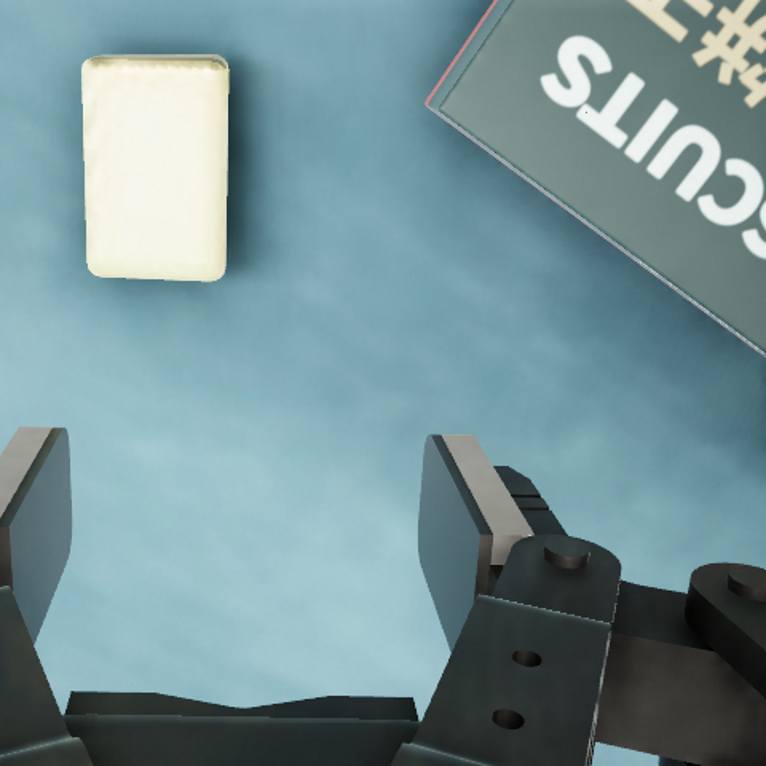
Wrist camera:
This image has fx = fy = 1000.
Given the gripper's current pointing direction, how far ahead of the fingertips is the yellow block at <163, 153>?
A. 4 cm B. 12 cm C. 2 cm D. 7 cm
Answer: A
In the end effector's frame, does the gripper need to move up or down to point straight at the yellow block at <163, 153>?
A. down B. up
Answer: B
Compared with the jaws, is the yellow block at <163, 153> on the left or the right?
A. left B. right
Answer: A
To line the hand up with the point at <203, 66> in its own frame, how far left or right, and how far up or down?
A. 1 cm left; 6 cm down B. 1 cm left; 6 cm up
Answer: B
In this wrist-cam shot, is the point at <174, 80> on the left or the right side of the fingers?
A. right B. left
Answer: B
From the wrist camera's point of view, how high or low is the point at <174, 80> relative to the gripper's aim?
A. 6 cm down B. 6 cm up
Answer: B
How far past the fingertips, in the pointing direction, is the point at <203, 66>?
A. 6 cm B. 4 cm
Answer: B
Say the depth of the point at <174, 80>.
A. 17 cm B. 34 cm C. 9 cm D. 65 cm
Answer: A
